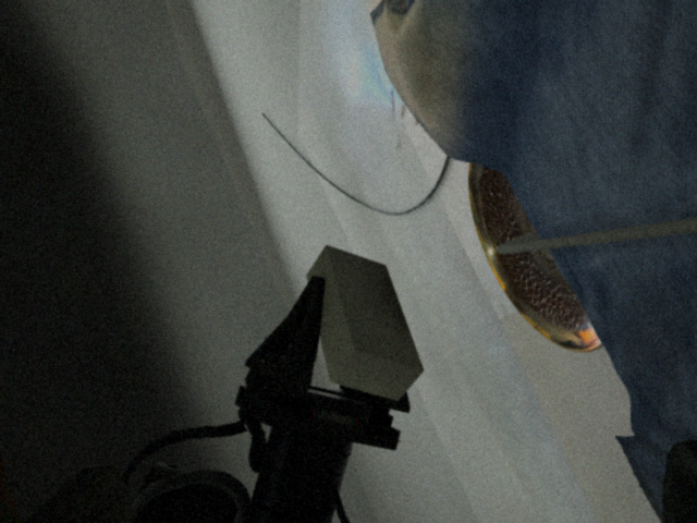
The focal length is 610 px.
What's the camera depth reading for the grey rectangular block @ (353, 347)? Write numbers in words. three hundred fifty-nine millimetres
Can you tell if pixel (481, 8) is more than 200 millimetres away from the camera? yes
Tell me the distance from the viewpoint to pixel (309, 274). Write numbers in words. four hundred forty-four millimetres
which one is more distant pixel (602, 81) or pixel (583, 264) pixel (583, 264)
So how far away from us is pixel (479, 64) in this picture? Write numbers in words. three hundred thirty-four millimetres
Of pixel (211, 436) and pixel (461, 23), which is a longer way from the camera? pixel (211, 436)
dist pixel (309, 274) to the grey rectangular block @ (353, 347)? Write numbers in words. ninety-nine millimetres
